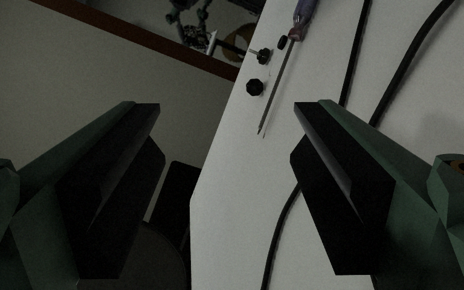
| the screwdriver at (304, 8) lateral offset from jaws (mm) | right 90 |
| the screwdriver at (304, 8) forward offset from the jaw tips along the approach axis (mm) | 295 |
| offset from gripper axis to the black power cord at (432, 20) (mm) | right 107, up 32 |
